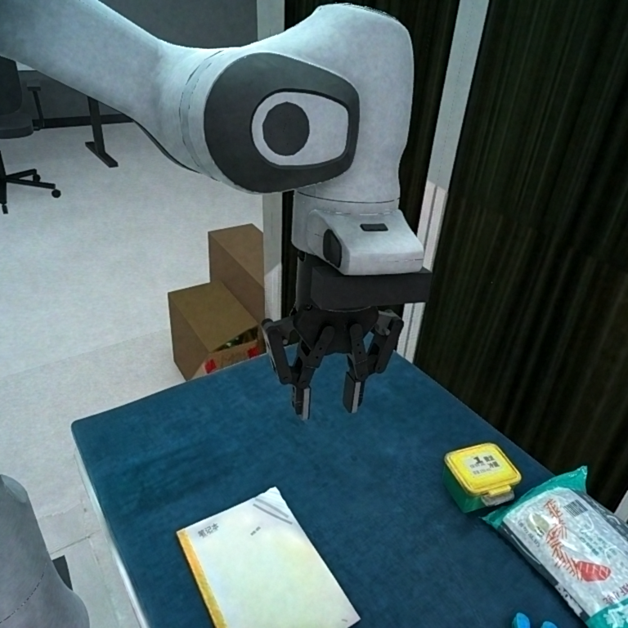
Question: I'd like the distance from the camera to the white notepad at (271, 552). Round it.
Answer: It's 26 in away.

Question: I'd like the distance from the camera to the yellow lidded food box at (464, 497). Round it.
Answer: It's 29 in away.

Question: I'd like the distance from the camera to the spot at (47, 612). Round it.
Answer: It's 19 in away.

Question: I'd like the distance from the camera to the spot at (274, 51). Round it.
Answer: It's 13 in away.

Question: I'd like the distance from the camera to the spot at (407, 98). Round it.
Answer: It's 15 in away.

Question: I'd like the distance from the camera to the spot at (599, 560). Round it.
Answer: It's 25 in away.

Question: Order the spot at (254, 147) and the spot at (31, 508) by distance to the camera: which is closest?
Answer: Closer: the spot at (254, 147)

